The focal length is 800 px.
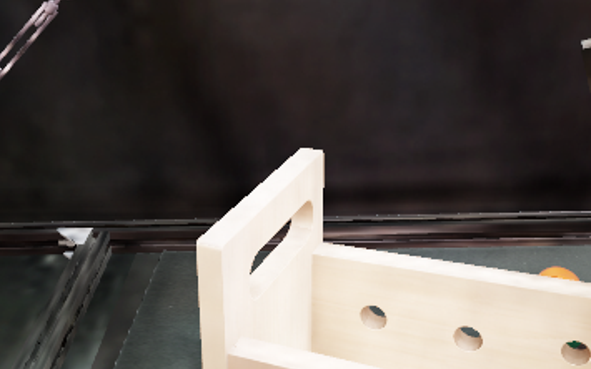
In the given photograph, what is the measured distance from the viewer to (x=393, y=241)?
0.62 metres

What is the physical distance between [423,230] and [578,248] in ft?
0.38

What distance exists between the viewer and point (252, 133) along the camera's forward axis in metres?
0.61

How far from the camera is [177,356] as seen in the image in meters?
0.50

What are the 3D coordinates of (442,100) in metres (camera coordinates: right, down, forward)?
(0.109, -0.063, 0.599)

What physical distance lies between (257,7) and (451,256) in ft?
0.77

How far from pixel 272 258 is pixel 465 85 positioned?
0.804ft

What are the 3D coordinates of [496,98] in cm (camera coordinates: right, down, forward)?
(14.9, -6.4, 59.8)

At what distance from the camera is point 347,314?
18.15 inches

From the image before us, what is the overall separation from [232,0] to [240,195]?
0.15 meters

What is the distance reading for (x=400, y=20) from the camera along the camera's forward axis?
0.57 m

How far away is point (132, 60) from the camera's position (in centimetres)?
58.6

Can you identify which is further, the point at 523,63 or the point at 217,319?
the point at 523,63

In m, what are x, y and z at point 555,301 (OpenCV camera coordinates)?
(0.129, 0.058, 0.409)

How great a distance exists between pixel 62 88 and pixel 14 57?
0.150 ft

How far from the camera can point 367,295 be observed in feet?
1.48

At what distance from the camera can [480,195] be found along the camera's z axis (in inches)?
24.88

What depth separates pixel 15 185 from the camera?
0.63 meters

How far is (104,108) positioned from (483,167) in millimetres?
294
